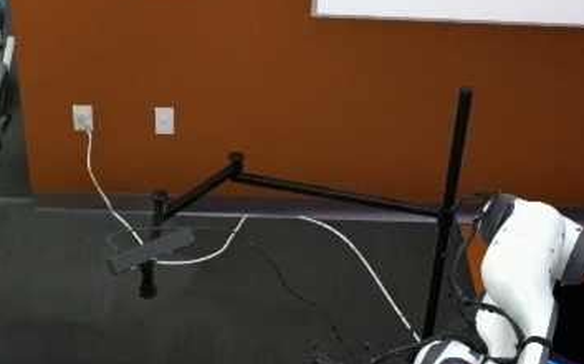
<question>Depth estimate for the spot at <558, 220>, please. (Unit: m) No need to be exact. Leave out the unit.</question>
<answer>1.7</answer>
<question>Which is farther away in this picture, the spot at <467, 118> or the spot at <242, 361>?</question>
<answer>spot at <242, 361></answer>
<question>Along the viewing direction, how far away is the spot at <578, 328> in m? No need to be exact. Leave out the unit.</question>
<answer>2.3</answer>
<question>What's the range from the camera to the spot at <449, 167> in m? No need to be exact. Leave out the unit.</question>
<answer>2.2</answer>
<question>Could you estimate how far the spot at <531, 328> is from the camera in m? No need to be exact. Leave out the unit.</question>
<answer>1.6</answer>
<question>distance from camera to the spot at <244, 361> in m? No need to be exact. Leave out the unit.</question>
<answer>3.5</answer>
